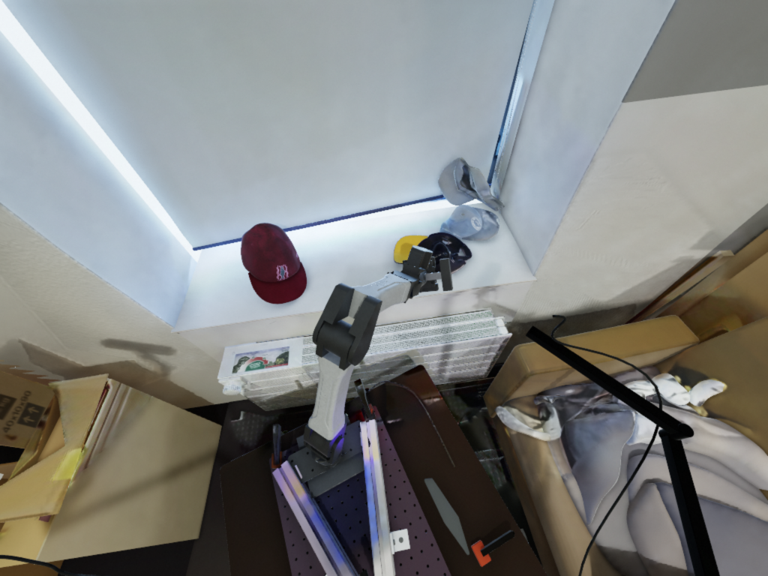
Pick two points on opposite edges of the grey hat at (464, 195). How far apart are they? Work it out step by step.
Physical size: about 16.7 cm
Edge pixels: (452, 204), (486, 180)
Size in the image = sqrt((486 - 452)^2 + (204 - 180)^2) = 42 px
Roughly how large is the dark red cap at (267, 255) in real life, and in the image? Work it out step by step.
Physical size: about 27.1 cm
Edge pixels: (254, 225), (289, 301)
Size in the image = sqrt((289 - 254)^2 + (301 - 225)^2) = 84 px
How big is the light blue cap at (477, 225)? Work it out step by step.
Physical size: about 19.8 cm
Edge pixels: (448, 218), (497, 231)
Size in the image = sqrt((497 - 448)^2 + (231 - 218)^2) = 51 px
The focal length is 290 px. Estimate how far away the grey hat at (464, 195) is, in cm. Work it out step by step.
Depth = focal length * physical size / size in the image = 290 * 16.7 / 42 = 115.3 cm
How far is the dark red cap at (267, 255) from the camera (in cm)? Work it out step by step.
Depth = focal length * physical size / size in the image = 290 * 27.1 / 84 = 93.6 cm
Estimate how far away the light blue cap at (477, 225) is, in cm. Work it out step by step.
Depth = focal length * physical size / size in the image = 290 * 19.8 / 51 = 112.6 cm
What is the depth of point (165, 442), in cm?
115.2
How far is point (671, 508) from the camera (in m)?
0.77
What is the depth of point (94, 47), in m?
0.68
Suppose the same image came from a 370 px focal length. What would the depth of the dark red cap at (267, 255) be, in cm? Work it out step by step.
Depth = focal length * physical size / size in the image = 370 * 27.1 / 84 = 119.4 cm
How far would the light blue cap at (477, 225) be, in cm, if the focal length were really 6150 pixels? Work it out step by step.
Depth = focal length * physical size / size in the image = 6150 * 19.8 / 51 = 2387.6 cm
